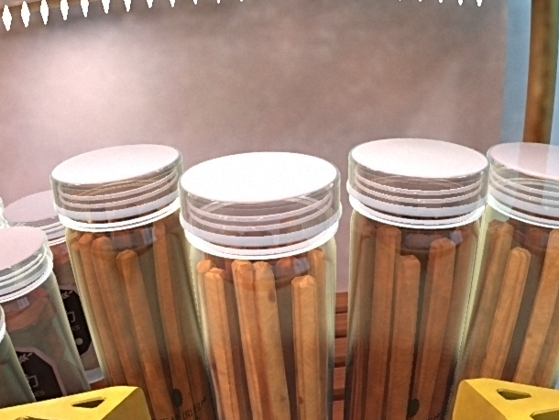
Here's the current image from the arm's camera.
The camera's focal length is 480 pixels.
How much should the hand move in the plane perpendicular to the gripper's axis to point right at the spot at x=275, y=100, in inches? Reply in plain English.
I'd say 0.8 inches to the left and 0.4 inches up.
gripper to the breadstick container near x=422, y=259: go left or go right? Reply in plain English.
The breadstick container near x=422, y=259? right.
How far to the left or right of where the gripper is pointing is the clear breadstick container near x=268, y=341, in inches? Reply in plain English.
For the clear breadstick container near x=268, y=341: 0.4 inches to the left.
Is the spot at x=90, y=67 right of the gripper or left of it? Reply in plain English.
Easy: left.
In gripper-forward terms, how far away is the clear breadstick container near x=268, y=341 from the tips, in inches? Reply in plain English.
Approx. 2.4 inches.
What's the along-axis gap between the gripper tips and the breadstick container near x=422, y=259, in inches? Reply in plain English.
3.1 inches.
What's the range from the camera to the spot at x=275, y=100, in inches? Reply in plain English.
Approximately 16.4 inches.
